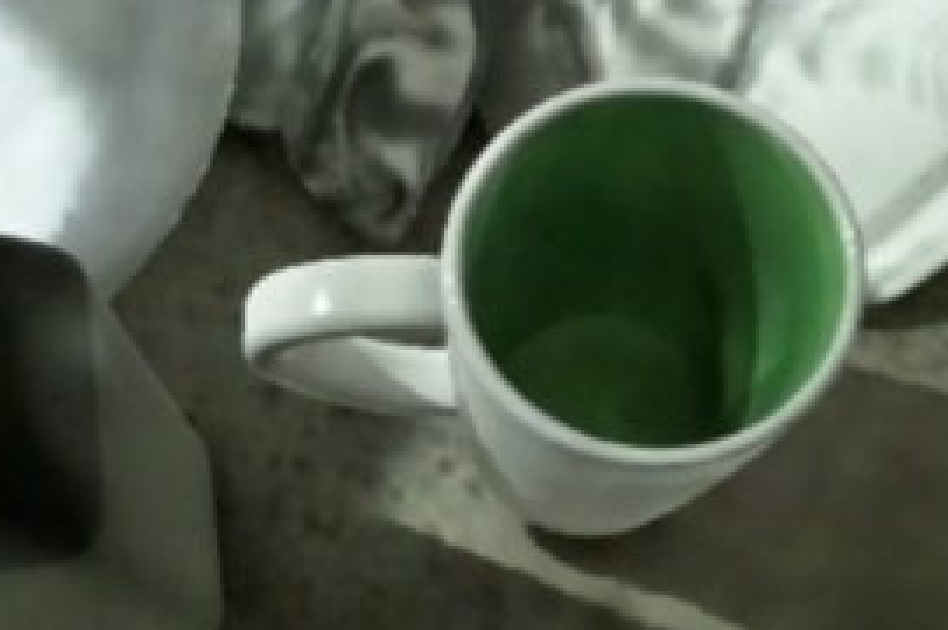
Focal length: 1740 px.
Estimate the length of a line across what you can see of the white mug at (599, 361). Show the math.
True size ≈ 8.6 cm
Edges: (475, 165), (687, 500)
Apparent size = sqrt((687 - 475)^2 + (500 - 165)^2) = 396 px
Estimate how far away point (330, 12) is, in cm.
49.6
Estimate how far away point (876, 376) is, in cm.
49.6
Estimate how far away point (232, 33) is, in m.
0.48
